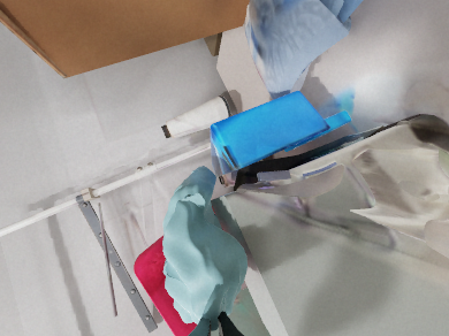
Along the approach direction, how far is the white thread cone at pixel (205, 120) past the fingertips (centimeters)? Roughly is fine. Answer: 33 centimeters.
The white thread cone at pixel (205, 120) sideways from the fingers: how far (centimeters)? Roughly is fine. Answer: Left 2 centimeters.
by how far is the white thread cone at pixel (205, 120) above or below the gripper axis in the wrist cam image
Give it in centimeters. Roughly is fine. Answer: Up 26 centimeters.
